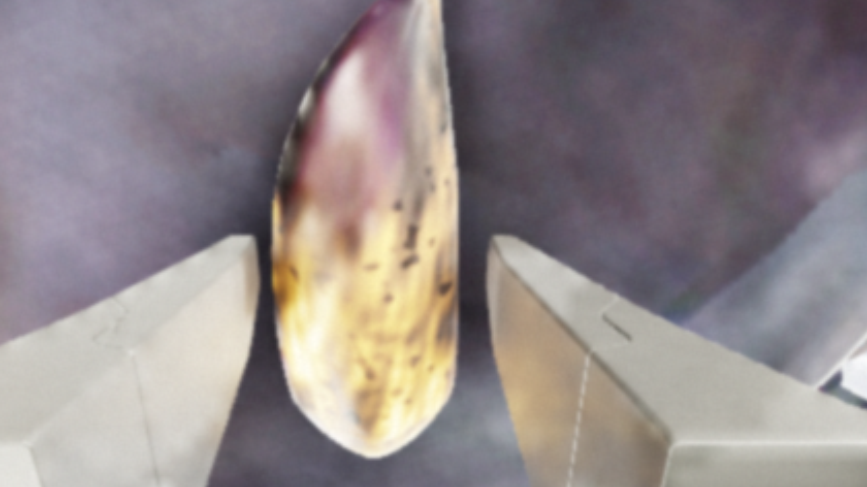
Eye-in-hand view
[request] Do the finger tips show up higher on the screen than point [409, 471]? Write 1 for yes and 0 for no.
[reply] 1.
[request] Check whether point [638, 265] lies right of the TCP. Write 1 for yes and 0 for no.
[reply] 1
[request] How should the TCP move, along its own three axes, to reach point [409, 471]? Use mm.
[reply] The fingertips will meet point [409, 471] after a gripper-frame move of 7 millimeters to the right, 62 millimeters down and 9 millimeters forward.
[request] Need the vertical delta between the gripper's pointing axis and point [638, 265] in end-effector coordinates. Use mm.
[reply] Seen from the wrist camera, point [638, 265] sits off the gripper axis vertically, at 11 millimeters down.
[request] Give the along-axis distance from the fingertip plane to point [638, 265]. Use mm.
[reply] Along the tool axis, point [638, 265] sits beyond the tool tip by 12 millimeters.
